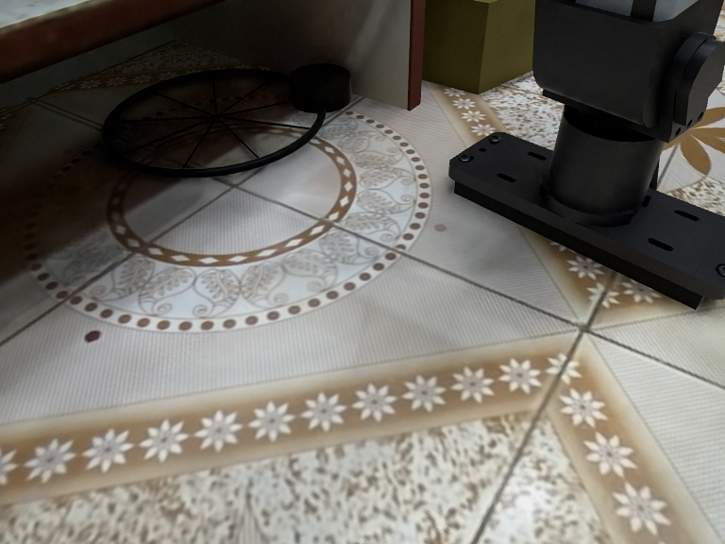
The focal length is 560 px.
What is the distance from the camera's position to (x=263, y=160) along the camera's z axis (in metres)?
0.457

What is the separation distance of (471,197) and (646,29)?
0.595 ft

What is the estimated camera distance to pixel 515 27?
0.534m

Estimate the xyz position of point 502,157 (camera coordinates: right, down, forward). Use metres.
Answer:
(0.105, -0.086, 0.419)

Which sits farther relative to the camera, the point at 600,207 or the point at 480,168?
the point at 480,168

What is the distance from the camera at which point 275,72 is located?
58.3 centimetres

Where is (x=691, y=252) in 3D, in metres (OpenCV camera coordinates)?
(0.196, -0.012, 0.335)

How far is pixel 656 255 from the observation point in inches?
13.13

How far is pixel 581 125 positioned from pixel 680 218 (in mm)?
94

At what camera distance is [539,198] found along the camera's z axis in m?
0.379

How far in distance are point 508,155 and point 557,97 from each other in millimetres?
81

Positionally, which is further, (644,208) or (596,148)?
(644,208)

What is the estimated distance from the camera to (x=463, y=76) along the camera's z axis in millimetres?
547

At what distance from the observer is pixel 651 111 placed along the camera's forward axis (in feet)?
0.942

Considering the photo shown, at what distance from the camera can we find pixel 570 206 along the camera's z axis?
0.357 meters

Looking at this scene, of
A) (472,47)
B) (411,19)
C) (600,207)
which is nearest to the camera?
(600,207)

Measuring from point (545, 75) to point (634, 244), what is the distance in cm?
11.7

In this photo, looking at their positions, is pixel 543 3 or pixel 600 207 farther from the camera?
pixel 600 207

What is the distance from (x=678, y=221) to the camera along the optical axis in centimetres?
35.7

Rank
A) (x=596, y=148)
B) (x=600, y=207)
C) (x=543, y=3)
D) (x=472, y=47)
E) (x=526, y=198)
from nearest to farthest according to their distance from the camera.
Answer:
(x=543, y=3) < (x=596, y=148) < (x=600, y=207) < (x=526, y=198) < (x=472, y=47)

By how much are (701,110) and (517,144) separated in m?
0.139

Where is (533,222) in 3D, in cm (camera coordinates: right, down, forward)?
(11.8, -3.4, 38.7)

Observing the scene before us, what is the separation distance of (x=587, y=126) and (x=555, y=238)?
8.0 centimetres
